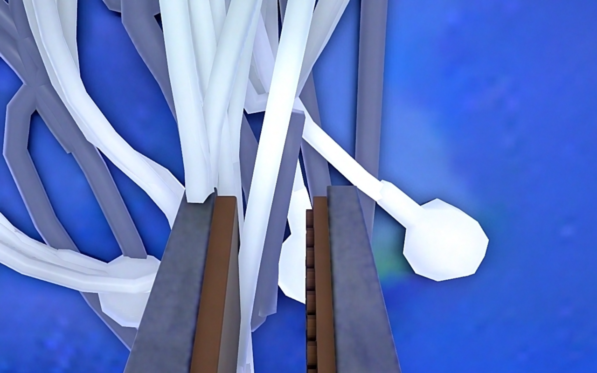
Prompt: Does the camera see point x=225, y=17 from a shorter distance than point x=588, y=60?
Response: Yes.

Prompt: Tell me the distance from the viewpoint to point x=132, y=107. I need it in cm. Number only.
Response: 13.0

Prompt: Please compare point x=243, y=364 and point x=544, y=231 and say which is nearer to the camera.
Response: point x=243, y=364

Prompt: Guess how far point x=58, y=304 is from the lens. I need it in cm. Number only.
Response: 14.9

